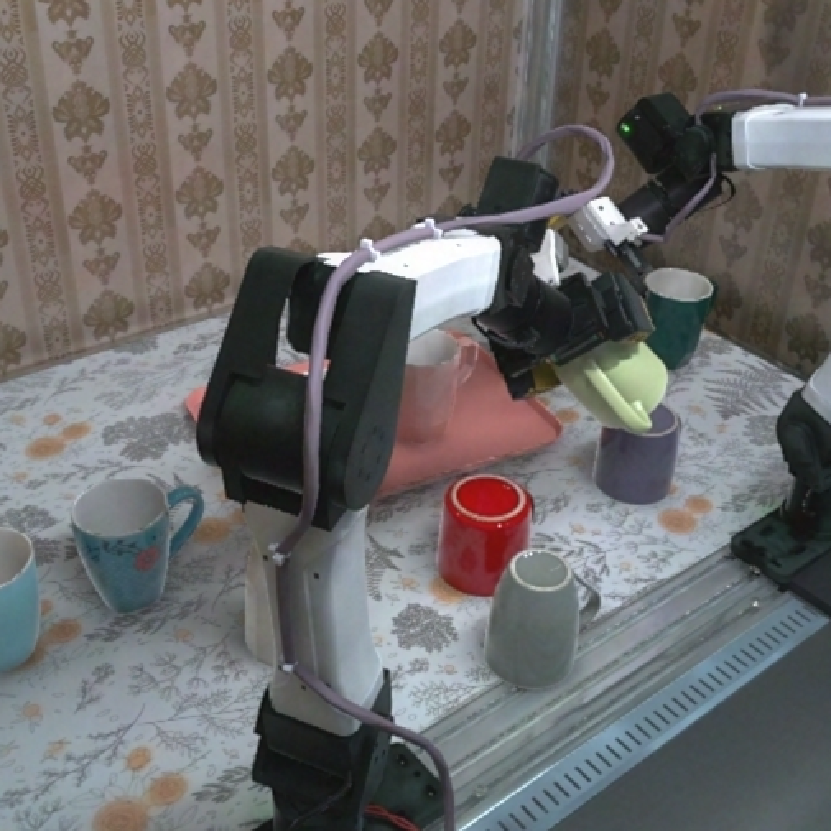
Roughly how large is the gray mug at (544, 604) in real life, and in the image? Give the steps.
Physical size: about 12.0 cm
Edge pixels: (508, 684), (565, 559)
Size in the image = sqrt((565 - 508)^2 + (684 - 559)^2) = 137 px
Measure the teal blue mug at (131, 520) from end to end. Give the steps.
Physical size: about 10.4 cm
Edge pixels: (95, 588), (152, 482)
Size in the image = sqrt((152 - 95)^2 + (588 - 482)^2) = 120 px
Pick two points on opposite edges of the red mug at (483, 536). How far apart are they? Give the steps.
Physical size: about 11.7 cm
Edge pixels: (475, 597), (493, 474)
Size in the image = sqrt((493 - 475)^2 + (597 - 474)^2) = 124 px
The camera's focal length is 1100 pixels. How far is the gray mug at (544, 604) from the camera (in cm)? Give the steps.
Depth = focal length * physical size / size in the image = 1100 * 12.0 / 137 = 96.4 cm
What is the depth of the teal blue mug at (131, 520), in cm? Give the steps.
Depth = focal length * physical size / size in the image = 1100 * 10.4 / 120 = 95.3 cm
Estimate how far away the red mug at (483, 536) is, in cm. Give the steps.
Depth = focal length * physical size / size in the image = 1100 * 11.7 / 124 = 103.8 cm
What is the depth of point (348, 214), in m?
1.590
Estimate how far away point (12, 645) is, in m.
0.913
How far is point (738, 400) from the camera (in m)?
1.353
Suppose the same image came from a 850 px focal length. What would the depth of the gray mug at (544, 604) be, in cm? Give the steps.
Depth = focal length * physical size / size in the image = 850 * 12.0 / 137 = 74.5 cm
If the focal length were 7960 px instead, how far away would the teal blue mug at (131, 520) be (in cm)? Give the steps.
Depth = focal length * physical size / size in the image = 7960 * 10.4 / 120 = 689.9 cm
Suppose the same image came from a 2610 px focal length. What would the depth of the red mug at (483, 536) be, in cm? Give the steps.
Depth = focal length * physical size / size in the image = 2610 * 11.7 / 124 = 246.3 cm
